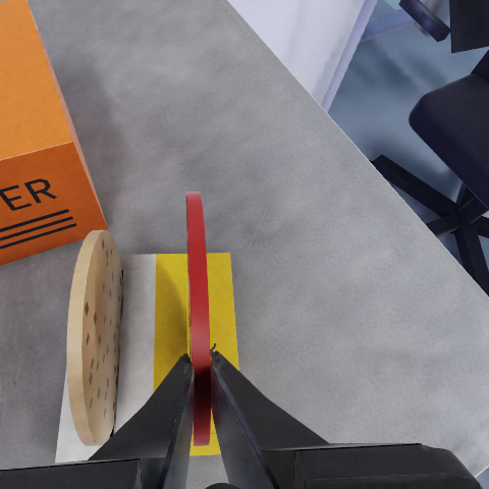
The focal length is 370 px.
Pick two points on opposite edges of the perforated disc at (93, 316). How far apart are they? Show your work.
True span: about 9.9 cm
Opposite edges: (86, 445), (99, 230)
Span in pixels = sqrt((99 - 86)^2 + (445 - 230)^2) = 215 px
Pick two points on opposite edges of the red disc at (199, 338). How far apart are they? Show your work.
True span: about 9.6 cm
Opposite edges: (195, 191), (202, 445)
Span in pixels = sqrt((202 - 195)^2 + (445 - 191)^2) = 254 px
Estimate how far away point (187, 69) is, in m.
0.393
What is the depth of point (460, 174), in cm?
75.1
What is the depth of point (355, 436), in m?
0.247
